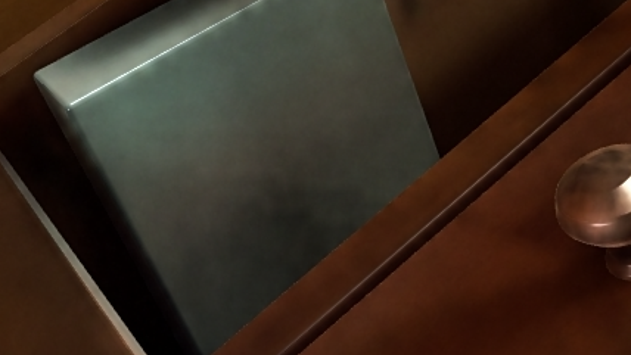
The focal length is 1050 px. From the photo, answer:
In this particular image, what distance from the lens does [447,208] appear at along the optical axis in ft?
0.86

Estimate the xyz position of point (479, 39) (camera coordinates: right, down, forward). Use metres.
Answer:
(0.097, -0.082, 0.612)

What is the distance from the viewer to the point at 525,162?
26.1 centimetres

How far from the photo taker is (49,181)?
1.702 ft

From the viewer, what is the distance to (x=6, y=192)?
14.96 inches

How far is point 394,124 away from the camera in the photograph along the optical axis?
20.78 inches

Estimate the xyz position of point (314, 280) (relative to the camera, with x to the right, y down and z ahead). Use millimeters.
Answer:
(0, 26, 267)

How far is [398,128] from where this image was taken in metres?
0.53

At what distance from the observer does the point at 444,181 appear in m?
0.27

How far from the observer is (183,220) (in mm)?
490

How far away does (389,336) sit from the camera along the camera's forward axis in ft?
0.78
